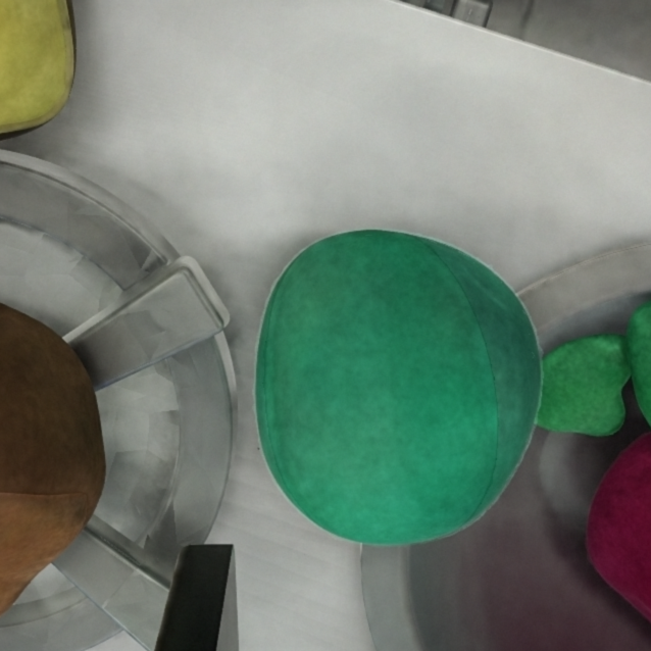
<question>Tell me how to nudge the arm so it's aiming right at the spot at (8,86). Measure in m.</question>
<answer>0.091 meters left; 0.064 meters up.</answer>
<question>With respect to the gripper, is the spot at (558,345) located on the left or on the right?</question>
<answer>Right.</answer>
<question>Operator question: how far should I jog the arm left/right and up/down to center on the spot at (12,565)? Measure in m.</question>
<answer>0.091 meters left; 0.028 meters down.</answer>
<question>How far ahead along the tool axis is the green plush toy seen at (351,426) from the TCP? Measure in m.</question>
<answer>~0.065 meters.</answer>
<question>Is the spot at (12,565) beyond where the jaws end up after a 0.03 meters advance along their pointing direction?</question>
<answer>Yes.</answer>
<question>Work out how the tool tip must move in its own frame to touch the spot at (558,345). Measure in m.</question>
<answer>0.038 meters right; 0.013 meters down; 0.167 meters forward.</answer>
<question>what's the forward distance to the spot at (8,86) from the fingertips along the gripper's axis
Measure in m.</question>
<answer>~0.077 meters.</answer>
